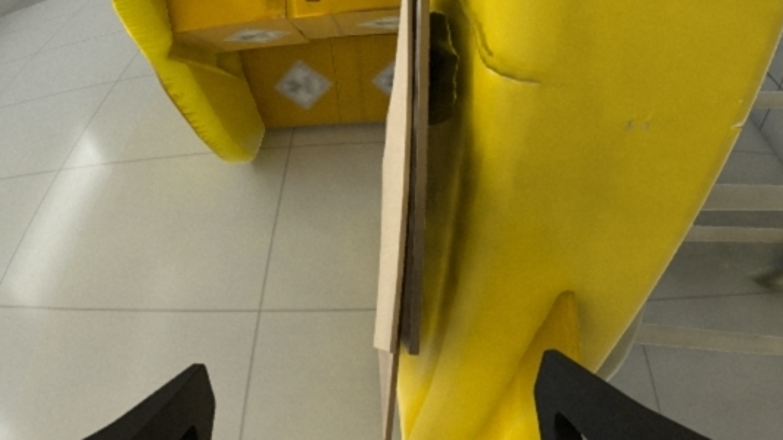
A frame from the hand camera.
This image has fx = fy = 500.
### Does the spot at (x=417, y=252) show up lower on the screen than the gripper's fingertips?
no

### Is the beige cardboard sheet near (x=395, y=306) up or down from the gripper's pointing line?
down

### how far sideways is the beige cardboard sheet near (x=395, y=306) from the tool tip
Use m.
right by 0.007 m

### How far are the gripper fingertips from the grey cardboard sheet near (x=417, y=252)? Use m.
0.060 m

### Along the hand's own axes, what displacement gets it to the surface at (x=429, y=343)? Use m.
right by 0.040 m, then down by 0.124 m, then forward by 0.160 m

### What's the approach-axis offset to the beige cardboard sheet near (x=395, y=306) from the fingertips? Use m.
0.043 m

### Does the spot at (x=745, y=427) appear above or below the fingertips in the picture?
below

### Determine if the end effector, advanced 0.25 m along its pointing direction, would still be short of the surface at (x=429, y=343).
no

